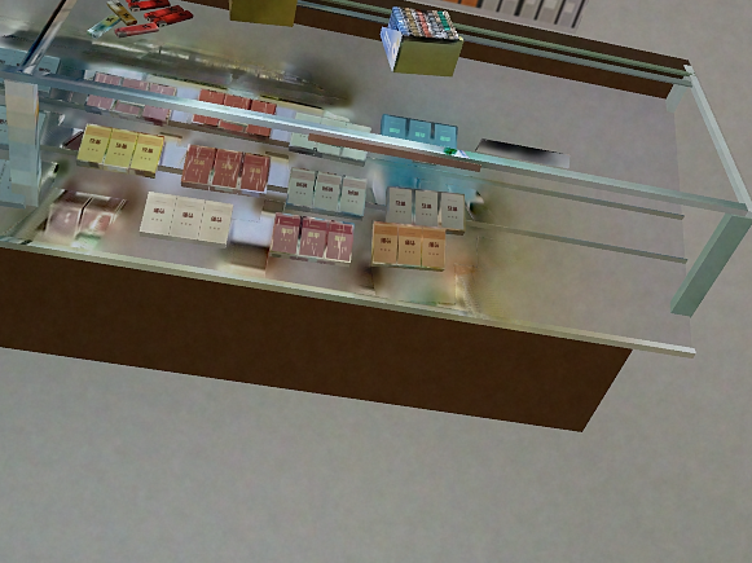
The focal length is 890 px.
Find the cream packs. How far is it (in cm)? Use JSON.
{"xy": [159, 206], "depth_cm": 174.4}
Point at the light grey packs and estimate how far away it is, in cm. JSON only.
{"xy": [453, 205], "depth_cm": 188.4}
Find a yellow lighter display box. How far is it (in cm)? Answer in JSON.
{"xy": [255, 4], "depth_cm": 177.8}
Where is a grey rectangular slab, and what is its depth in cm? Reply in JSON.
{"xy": [542, 157], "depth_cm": 165.3}
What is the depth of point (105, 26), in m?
1.66
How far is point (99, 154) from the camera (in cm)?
176.9
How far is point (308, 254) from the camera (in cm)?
176.1
